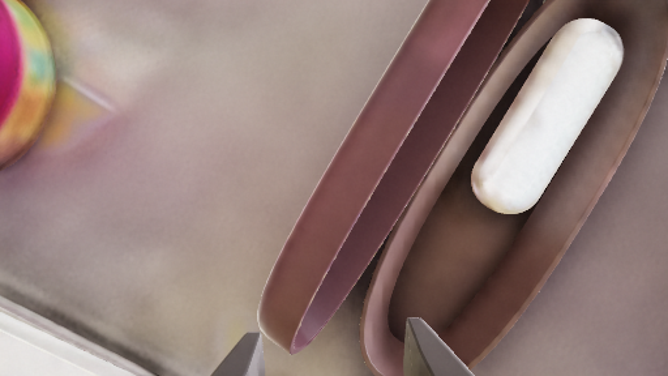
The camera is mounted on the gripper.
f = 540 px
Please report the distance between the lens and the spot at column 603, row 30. Around 17.7 cm.
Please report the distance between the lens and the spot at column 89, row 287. Around 21.3 cm.
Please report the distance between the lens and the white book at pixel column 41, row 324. Around 20.7 cm.
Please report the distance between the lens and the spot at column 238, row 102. Around 21.1 cm.
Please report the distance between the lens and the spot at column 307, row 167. Around 20.7 cm.
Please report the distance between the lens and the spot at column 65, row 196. Around 21.6 cm.
